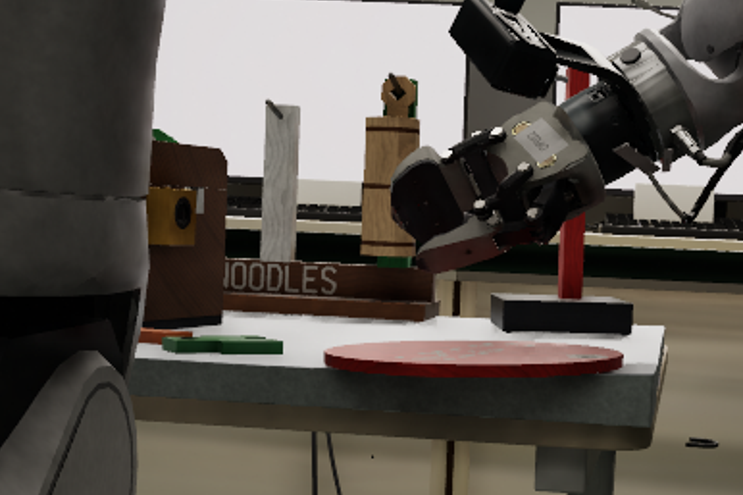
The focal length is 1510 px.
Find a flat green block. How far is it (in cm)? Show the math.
Location: (253, 341)
Edges: (162, 344), (282, 344)
Apparent size = 282 - 162 = 120 px
True size ≈ 7.1 cm
Depth = focal length × true size / apparent size = 1510 × 7.1 / 120 = 89.3 cm
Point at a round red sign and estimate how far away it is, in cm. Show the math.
Location: (563, 359)
Edges: (323, 359), (623, 359)
Apparent size = 623 - 323 = 300 px
True size ≈ 16.7 cm
Depth = focal length × true size / apparent size = 1510 × 16.7 / 300 = 84.1 cm
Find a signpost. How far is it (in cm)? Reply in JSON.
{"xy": [512, 318], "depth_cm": 115.1}
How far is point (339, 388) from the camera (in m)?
0.85
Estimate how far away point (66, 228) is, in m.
0.60
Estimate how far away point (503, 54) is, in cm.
80.3
